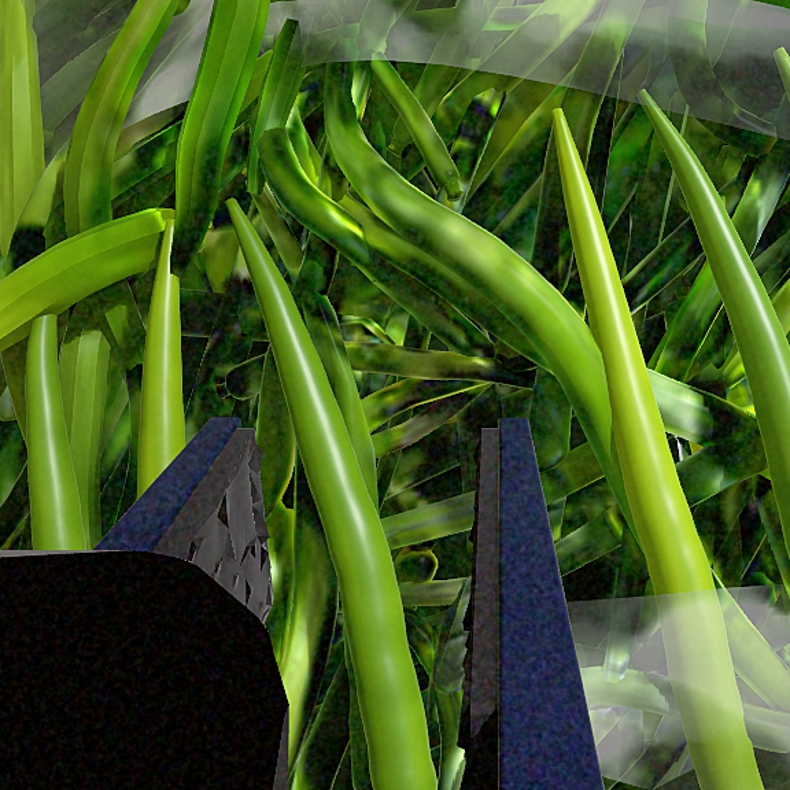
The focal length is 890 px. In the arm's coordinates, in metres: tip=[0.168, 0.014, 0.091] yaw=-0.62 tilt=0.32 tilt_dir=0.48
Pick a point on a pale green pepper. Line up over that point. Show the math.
Pale green pepper: at (678, 552)
Where the gripper would land: (368, 431)
Error right in the image ≈ 0.060 m
Error up in the image ≈ -0.021 m
Image right, in the arm's axes = (cos(yaw), sin(yaw)) = (cos(-0.62), sin(-0.62)) = (0.814, -0.581)
Image up, in the arm's axes = (-sin(yaw), cos(yaw)) = (0.581, 0.814)
Move = error right × image right + error up × image up = 0.060 × (0.814, -0.581) + (-0.021) × (0.581, 0.814) = (0.037, -0.052) m
Goal = tip + move = (0.168, 0.014) + (0.037, -0.052) = (0.205, -0.038) m
Length of the move = √(0.037² + (-0.052)²) = 0.064 m
Lined up before moving (within 0.02 m)? 0.064 ≥ 0.02, so no
